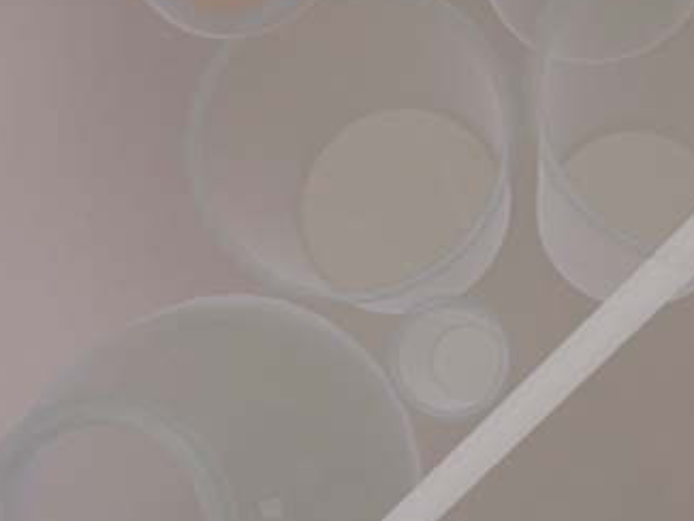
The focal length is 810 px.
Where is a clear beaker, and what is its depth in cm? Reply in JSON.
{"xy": [389, 139], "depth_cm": 17.3}
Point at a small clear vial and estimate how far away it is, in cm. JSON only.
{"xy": [470, 370], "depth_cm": 16.4}
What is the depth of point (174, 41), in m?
0.18
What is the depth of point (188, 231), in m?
0.18
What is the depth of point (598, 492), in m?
0.16
